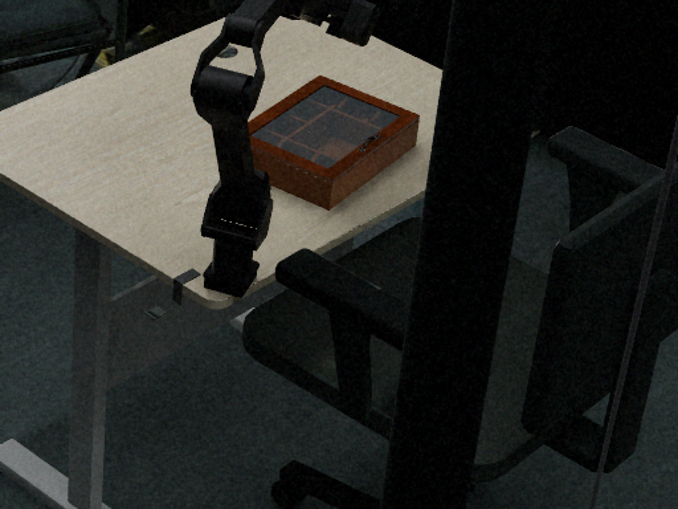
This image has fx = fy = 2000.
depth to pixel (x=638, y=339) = 9.2 feet
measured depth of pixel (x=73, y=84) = 10.9 feet
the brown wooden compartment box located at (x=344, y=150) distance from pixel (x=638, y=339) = 1.9 feet
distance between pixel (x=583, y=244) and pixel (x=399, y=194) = 1.9 feet
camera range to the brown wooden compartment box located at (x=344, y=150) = 10.2 feet
